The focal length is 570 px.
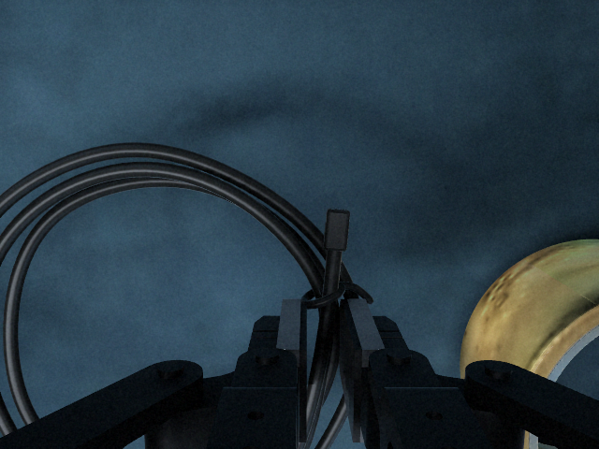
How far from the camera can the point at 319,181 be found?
0.663 feet

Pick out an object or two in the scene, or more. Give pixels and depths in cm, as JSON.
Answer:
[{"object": "black cable", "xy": [328, 358], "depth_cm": 15.2}]

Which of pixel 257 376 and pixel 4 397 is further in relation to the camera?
pixel 4 397

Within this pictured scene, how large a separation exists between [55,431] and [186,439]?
2.5 centimetres

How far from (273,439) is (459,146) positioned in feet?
0.48

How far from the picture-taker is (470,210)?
8.07 inches

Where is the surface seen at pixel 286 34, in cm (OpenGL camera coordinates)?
(-0.4, 6.4, -19.2)

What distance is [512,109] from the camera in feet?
0.65

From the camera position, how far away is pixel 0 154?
199 millimetres

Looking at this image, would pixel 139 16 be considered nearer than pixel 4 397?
Yes

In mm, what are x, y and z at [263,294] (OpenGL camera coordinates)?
(-13, -26, -210)

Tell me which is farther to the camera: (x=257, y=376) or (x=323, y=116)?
(x=323, y=116)

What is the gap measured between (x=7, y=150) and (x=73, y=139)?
23mm

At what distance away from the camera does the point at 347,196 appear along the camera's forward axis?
0.20 meters

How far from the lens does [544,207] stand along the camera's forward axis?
0.673 ft

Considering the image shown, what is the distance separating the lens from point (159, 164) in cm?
14.7

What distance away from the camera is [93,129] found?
197 mm

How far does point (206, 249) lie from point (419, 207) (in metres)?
0.08
